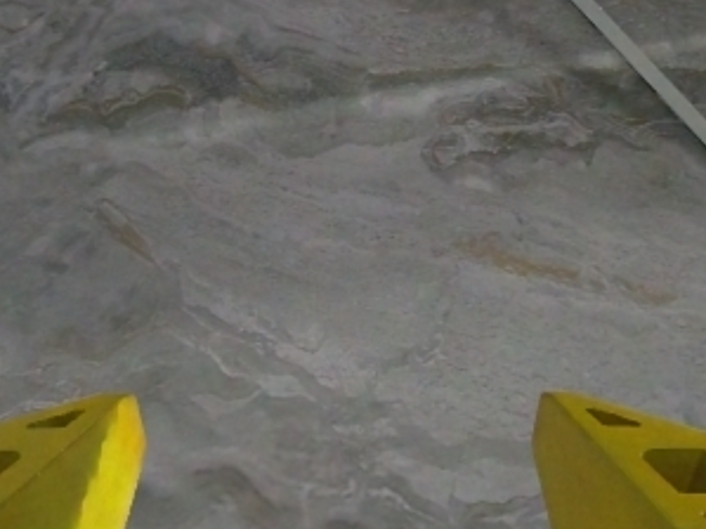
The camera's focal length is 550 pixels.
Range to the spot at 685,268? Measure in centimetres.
About 31.4 cm.
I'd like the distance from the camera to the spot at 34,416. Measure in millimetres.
Maybe 82 mm.
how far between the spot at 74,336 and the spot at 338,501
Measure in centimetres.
16.9 cm
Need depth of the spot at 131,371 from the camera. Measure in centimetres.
Its depth is about 30.7 cm.
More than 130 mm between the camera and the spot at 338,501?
Yes
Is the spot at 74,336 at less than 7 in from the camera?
No
